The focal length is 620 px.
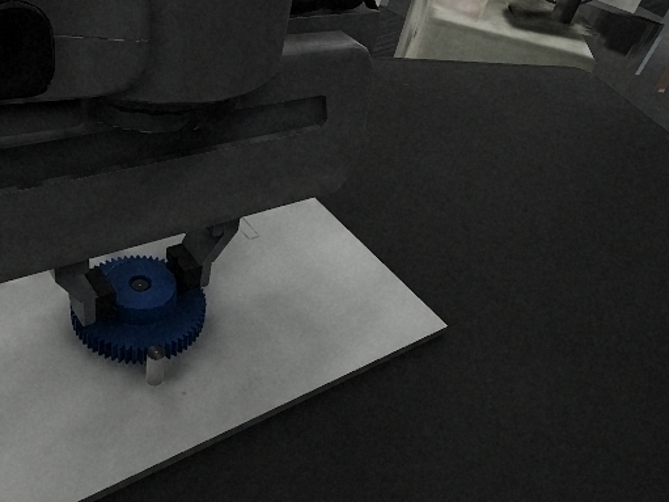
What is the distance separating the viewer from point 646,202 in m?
0.510

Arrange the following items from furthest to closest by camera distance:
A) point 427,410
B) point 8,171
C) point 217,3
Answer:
point 427,410 > point 8,171 > point 217,3

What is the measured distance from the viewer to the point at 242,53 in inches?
7.04

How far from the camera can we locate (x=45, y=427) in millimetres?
233

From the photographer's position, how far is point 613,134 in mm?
598

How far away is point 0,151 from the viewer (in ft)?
0.586

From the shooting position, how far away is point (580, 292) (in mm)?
398

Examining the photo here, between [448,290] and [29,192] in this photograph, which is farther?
[448,290]

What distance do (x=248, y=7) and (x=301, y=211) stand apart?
21.8 cm

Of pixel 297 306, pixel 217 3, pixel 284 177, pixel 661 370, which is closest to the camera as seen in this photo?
pixel 217 3

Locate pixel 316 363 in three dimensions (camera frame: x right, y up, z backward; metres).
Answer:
(-0.009, -0.054, -0.293)

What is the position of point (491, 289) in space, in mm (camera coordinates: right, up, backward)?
(94, -23, -380)

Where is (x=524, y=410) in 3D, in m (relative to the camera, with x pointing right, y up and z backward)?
(0.094, -0.080, -0.311)

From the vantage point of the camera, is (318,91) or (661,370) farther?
(661,370)

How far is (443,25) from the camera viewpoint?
4.444ft

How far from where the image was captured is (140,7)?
0.154 m

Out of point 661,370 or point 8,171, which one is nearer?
point 8,171

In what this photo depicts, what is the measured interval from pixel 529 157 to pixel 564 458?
290 mm

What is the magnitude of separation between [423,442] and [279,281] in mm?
112

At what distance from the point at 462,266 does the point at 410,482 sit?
0.162m

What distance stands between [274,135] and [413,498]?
0.528ft

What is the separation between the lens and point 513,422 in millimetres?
304

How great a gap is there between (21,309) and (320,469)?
15.5cm
